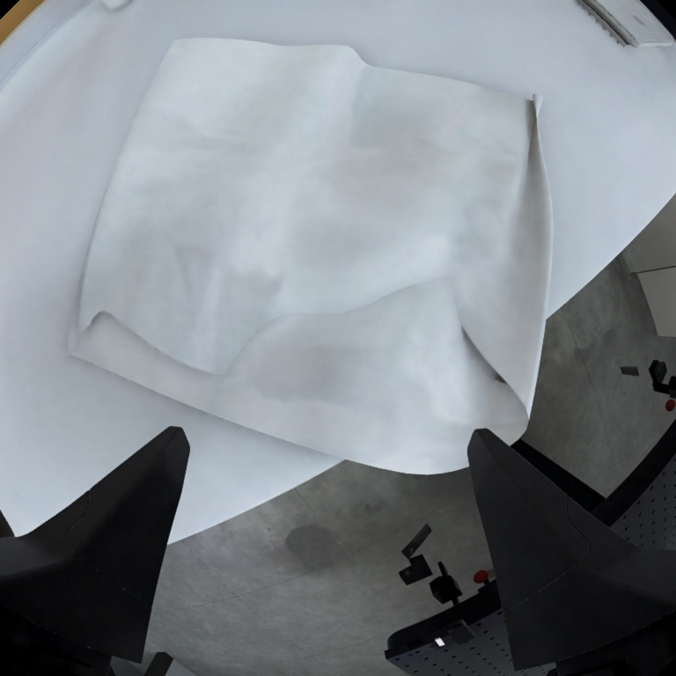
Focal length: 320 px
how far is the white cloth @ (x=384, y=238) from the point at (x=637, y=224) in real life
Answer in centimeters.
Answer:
20.6
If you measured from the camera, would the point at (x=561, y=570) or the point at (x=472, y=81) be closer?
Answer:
point at (x=561, y=570)
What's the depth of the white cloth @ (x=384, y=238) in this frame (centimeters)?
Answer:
14.1
